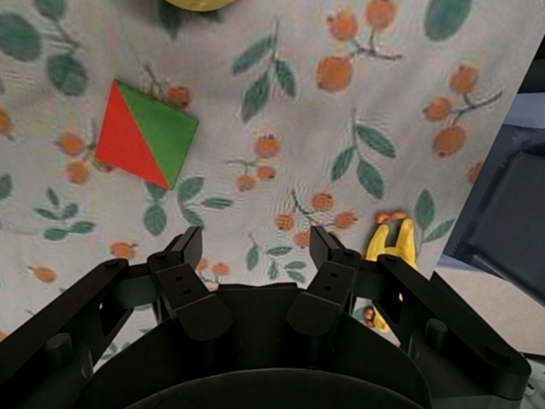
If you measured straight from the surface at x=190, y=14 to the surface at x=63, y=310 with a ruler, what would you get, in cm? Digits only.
19.2
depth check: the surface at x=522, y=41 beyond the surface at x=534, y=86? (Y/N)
N
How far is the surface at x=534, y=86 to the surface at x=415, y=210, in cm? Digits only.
31.8
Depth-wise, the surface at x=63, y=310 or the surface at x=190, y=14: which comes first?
surface at x=63, y=310
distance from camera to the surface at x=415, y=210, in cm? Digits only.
22.6
